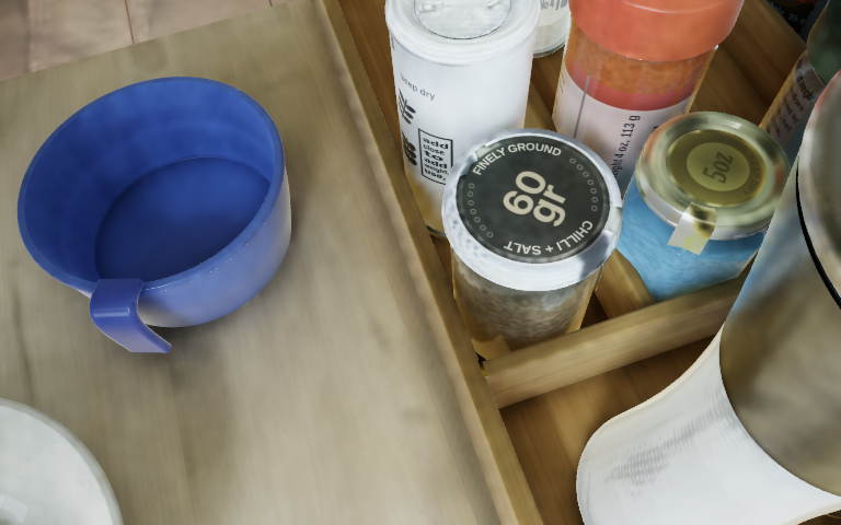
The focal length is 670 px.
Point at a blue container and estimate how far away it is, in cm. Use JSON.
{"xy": [207, 190], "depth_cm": 32.5}
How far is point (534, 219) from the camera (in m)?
0.20
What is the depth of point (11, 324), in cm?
30.0
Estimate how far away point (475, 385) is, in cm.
22.1
